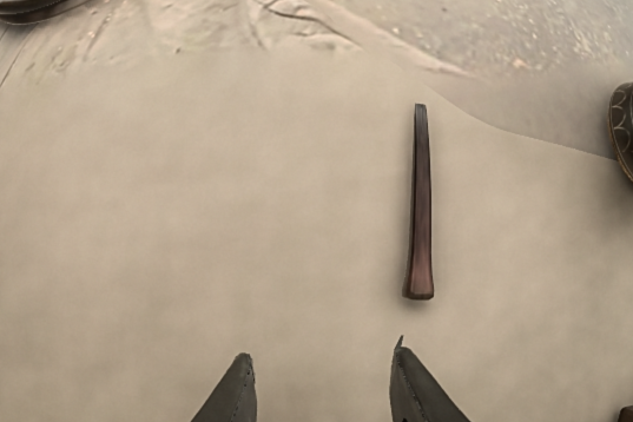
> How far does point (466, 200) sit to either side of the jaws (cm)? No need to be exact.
7 right
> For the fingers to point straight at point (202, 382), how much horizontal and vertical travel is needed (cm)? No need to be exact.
5 left and 5 down
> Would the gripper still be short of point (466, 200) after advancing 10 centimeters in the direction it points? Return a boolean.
False
